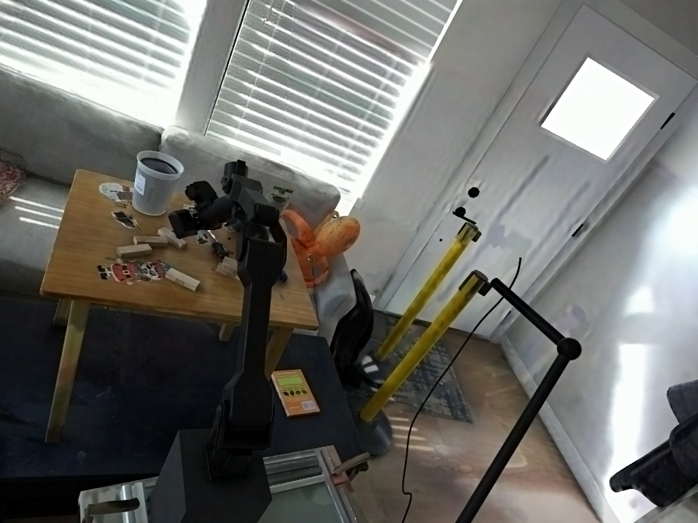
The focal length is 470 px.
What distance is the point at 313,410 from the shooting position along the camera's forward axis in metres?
1.678

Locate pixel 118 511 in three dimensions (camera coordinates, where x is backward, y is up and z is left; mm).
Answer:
(-829, -439, 405)

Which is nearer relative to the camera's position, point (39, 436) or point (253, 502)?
point (253, 502)

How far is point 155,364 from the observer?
154.4 centimetres

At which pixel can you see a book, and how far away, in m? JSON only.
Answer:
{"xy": [292, 386], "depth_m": 1.722}

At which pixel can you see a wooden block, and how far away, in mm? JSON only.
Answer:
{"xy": [129, 249], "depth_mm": 1091}

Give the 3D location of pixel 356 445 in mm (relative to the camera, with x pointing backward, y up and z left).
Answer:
(-1648, -644, -27)

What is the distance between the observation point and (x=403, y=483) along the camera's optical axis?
123.4 centimetres

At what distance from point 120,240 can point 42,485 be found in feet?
2.188

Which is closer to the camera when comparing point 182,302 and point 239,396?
point 239,396

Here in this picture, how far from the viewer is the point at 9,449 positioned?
1158mm

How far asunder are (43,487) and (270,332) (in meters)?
0.897

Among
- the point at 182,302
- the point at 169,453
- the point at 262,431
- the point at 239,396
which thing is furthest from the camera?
the point at 182,302

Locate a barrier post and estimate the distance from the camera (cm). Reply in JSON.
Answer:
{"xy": [372, 368], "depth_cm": 258.3}

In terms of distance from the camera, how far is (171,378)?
153.0cm

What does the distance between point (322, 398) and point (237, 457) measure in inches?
40.91

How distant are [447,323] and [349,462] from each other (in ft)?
3.113

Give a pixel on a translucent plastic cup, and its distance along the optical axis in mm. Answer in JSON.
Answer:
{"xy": [148, 197], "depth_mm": 1219}

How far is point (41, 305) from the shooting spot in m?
1.533

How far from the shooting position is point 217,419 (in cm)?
72.7

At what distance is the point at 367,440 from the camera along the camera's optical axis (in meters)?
2.171
